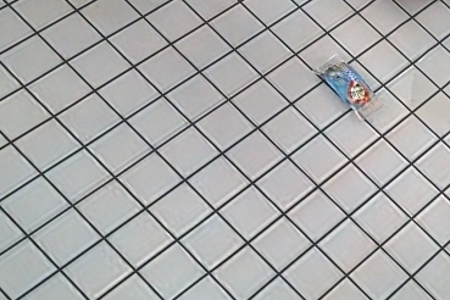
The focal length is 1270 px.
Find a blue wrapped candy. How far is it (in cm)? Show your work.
Location: (344, 85)
Edges: (324, 62), (374, 113)
Span in pixels = sqrt((374 - 324)**2 + (113 - 62)**2) = 71 px
Real span ~ 6.9 cm
Distance = focal length * real span / span in pixels = 1270 * 6.9 / 71 = 123.4 cm
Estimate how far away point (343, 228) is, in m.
1.112
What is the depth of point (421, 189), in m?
1.166
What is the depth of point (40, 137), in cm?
106.4
